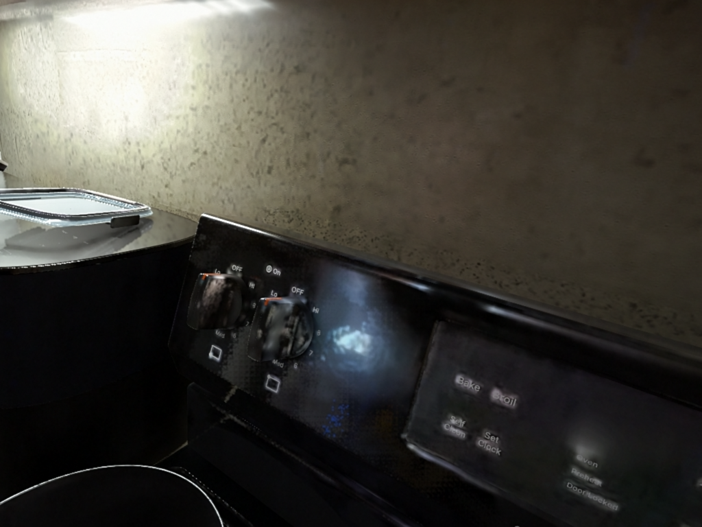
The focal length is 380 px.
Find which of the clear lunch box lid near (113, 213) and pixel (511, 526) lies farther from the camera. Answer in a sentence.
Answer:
I'd go with the clear lunch box lid near (113, 213).
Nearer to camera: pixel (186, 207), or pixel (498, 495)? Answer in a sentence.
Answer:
Pixel (498, 495) is closer to the camera.
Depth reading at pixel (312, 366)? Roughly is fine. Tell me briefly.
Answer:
Depth: 31 centimetres.
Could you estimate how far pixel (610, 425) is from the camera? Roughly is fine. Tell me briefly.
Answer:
Estimated at 22 centimetres.
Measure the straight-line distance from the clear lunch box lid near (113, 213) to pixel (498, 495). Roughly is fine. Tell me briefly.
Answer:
About 46 centimetres, straight-line.
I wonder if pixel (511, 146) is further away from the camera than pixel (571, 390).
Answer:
Yes
